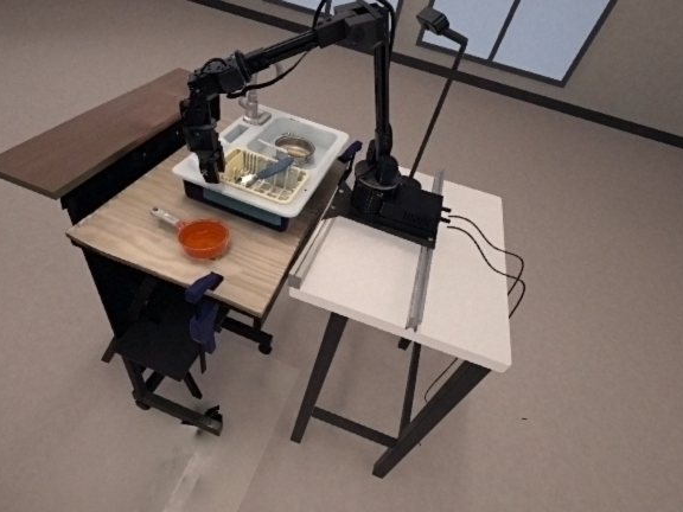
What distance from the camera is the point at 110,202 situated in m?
0.746

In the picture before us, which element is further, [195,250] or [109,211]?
[109,211]

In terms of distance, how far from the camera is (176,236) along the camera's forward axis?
0.718 m

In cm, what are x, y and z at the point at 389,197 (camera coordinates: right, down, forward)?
(10.0, -12.3, 79.9)

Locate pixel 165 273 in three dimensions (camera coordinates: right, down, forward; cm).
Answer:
(-31.2, 3.0, 65.2)

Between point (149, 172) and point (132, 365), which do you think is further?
point (132, 365)

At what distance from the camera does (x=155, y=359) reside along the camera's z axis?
3.029 feet

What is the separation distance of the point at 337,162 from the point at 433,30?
0.400 meters

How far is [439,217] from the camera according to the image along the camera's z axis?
780 mm

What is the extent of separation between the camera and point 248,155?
2.701 feet

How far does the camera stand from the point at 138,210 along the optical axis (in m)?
0.746

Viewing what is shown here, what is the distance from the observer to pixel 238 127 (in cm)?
91.2

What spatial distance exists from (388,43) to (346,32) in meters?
0.080

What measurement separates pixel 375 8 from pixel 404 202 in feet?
1.161

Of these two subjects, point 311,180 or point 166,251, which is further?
point 311,180

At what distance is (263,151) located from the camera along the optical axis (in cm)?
94.8

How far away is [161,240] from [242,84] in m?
0.331
